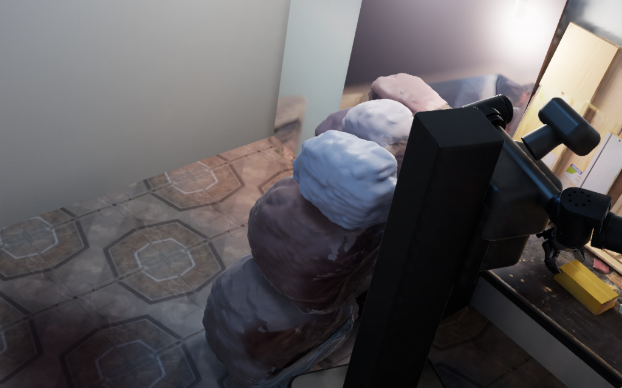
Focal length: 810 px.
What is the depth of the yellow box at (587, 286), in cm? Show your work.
Real size ≈ 18.8 cm
Opposite edges: (562, 265), (610, 307)
Size in the image = √((610 - 562)² + (307 - 265)²) = 64 px
Distance from the camera = focal length · real size / size in the image = 810 · 18.8 / 64 = 237.9 cm
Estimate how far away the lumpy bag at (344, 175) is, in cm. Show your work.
Real size ≈ 27.8 cm
Opposite edges: (329, 220), (358, 137)
Size in the image = √((358 - 329)² + (220 - 137)²) = 88 px
Distance from the camera = focal length · real size / size in the image = 810 · 27.8 / 88 = 255.9 cm
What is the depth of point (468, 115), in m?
1.972
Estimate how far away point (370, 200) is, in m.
2.419
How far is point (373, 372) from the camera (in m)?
2.369
